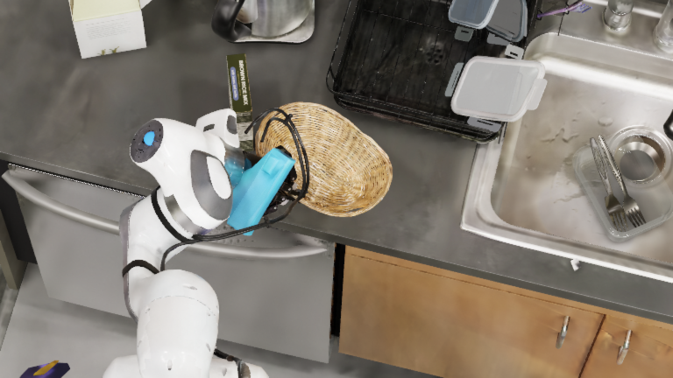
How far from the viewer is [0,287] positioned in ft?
15.52

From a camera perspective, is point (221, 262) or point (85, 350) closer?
point (221, 262)

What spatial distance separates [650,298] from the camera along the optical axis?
3838mm

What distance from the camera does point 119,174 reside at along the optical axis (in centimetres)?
389.7

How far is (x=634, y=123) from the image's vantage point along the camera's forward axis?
4086mm

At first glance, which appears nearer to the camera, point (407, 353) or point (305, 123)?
point (305, 123)

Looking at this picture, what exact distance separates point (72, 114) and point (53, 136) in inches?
2.00

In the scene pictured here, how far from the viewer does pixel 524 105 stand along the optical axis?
3.76 metres

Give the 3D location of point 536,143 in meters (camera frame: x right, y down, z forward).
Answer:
(0.348, -0.080, 4.064)

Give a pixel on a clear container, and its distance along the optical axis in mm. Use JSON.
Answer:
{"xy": [650, 205], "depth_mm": 4020}

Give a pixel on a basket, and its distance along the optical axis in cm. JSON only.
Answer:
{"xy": [357, 199], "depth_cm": 370.5}

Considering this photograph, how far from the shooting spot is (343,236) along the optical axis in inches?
152.19

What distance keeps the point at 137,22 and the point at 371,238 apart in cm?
52.9

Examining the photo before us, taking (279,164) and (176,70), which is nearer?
(279,164)

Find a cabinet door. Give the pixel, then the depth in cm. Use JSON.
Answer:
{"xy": [403, 328], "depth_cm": 432.1}

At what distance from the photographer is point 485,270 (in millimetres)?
3849

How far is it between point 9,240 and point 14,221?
10.7 centimetres

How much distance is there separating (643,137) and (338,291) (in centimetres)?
65.2

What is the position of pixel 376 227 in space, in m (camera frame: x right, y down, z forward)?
(0.066, 0.065, 3.872)

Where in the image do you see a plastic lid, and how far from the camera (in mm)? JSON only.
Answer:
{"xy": [499, 94], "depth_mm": 3814}

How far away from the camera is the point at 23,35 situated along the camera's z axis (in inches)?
156.81

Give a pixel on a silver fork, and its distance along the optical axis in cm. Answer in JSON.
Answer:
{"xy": [627, 201], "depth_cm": 401.1}
